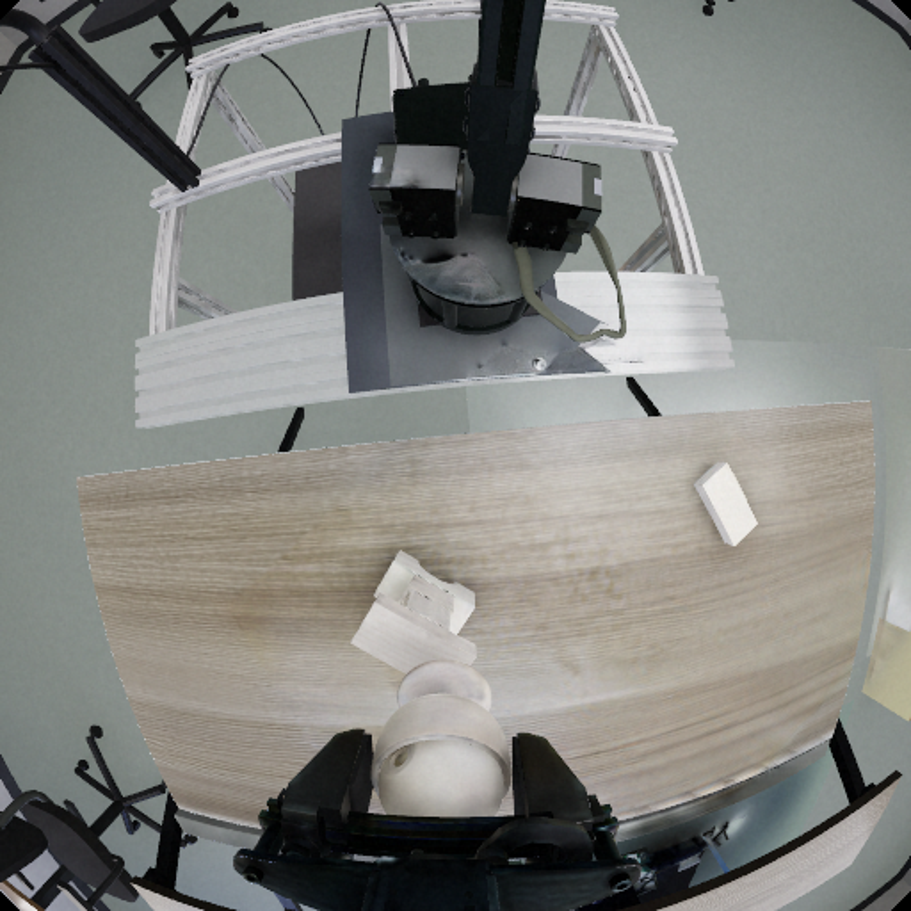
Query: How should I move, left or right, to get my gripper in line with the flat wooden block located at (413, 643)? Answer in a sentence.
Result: Relative to my fingers, the flat wooden block located at (413, 643) is on my left.
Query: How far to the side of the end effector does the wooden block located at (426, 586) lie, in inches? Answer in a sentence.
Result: The sideways correction needed to align the end effector with the wooden block located at (426, 586) is 0.5in left.
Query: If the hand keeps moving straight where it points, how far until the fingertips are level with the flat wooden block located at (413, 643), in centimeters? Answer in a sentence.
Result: Moving straight along its axis, the tool tip reaches the level of the flat wooden block located at (413, 643) after 7.5cm.
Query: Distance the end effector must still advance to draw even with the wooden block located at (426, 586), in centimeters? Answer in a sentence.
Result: The along-axis distance from the fingertips to the wooden block located at (426, 586) works out to 13.3cm.
